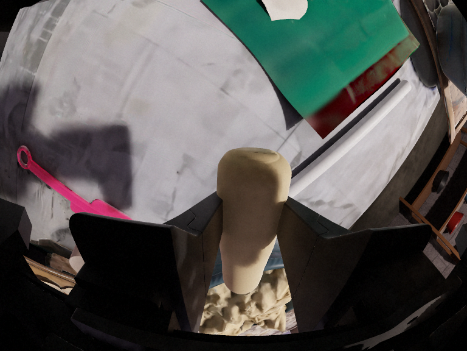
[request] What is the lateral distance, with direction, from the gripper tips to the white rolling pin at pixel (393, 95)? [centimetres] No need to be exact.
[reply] 22 to the right
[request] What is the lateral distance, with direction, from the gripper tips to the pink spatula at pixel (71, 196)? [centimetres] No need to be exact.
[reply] 21 to the left
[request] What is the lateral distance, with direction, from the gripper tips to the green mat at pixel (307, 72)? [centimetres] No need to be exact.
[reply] 7 to the right
